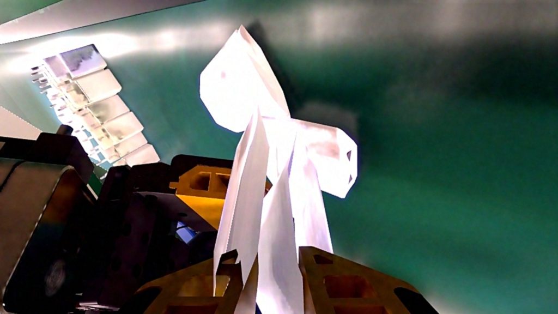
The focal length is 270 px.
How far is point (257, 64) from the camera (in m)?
0.24
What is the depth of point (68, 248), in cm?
10.5
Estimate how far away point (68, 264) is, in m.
0.09
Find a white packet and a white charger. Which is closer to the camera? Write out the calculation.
White packet: at (279, 211), depth: about 10.4 cm
White charger: at (122, 124), depth: about 47.3 cm
Depths: 10.4 < 47.3
Answer: white packet
